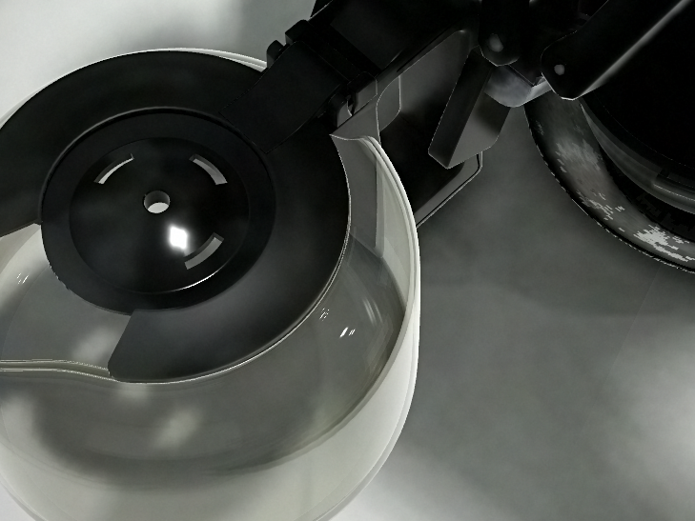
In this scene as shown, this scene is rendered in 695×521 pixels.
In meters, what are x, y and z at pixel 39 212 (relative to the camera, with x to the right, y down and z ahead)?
(-0.074, -0.011, 0.502)

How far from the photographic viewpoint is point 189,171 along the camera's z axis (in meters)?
0.506

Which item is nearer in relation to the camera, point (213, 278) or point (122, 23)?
point (213, 278)

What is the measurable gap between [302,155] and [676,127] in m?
0.157

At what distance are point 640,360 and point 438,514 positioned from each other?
74 mm

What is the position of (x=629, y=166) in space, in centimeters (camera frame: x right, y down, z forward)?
(7.7, -2.6, 57.0)

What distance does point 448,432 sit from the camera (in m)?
0.581

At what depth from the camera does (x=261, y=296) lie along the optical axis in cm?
49.1

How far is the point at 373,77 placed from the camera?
0.515m

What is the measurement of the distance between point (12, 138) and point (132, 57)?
37mm

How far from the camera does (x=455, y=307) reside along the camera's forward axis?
60.0 centimetres

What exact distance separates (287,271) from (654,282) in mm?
150

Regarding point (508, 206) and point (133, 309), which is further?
point (508, 206)

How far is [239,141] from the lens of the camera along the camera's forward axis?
51.3 cm

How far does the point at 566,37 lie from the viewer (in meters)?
0.493

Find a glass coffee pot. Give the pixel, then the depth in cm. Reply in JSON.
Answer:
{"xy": [166, 403], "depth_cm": 49.0}

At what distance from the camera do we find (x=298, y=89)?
51.5 cm

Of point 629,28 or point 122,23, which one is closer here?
point 629,28
